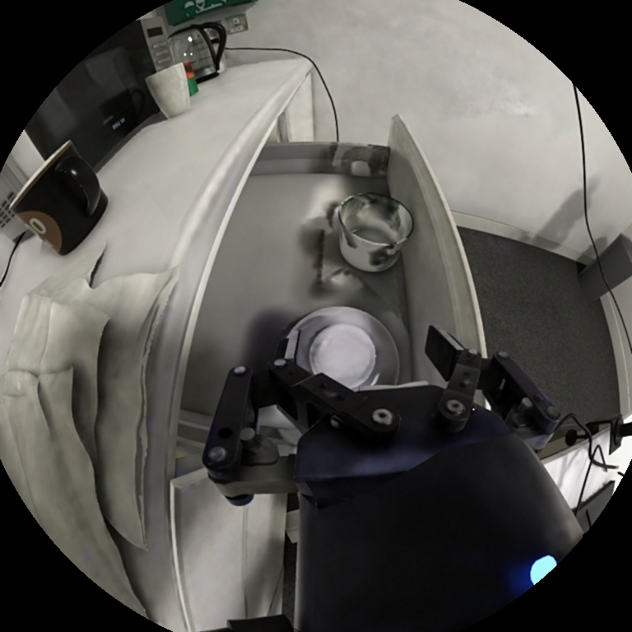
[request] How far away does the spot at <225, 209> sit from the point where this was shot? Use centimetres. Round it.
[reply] 19
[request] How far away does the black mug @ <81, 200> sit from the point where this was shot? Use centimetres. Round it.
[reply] 13
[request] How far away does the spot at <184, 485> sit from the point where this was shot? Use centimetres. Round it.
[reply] 14
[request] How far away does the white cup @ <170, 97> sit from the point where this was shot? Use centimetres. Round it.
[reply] 23
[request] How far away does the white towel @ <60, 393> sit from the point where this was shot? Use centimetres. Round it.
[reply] 7
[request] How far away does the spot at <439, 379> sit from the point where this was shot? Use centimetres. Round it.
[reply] 21
